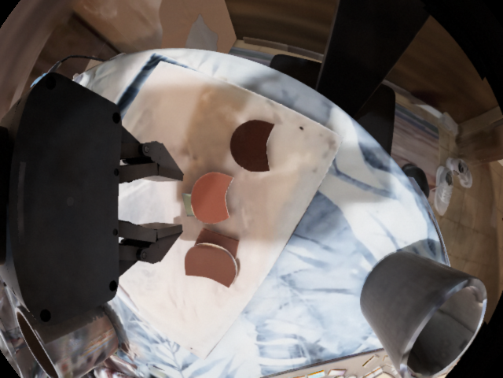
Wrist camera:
The brown curved mosaic tile near (253, 157) less wide than 1.5 centimeters?
no
What would the brown curved mosaic tile near (253, 157) measure tip to tip?
5 centimeters
The orange half round tile near (211, 204) is how far from the camera?
17 centimeters
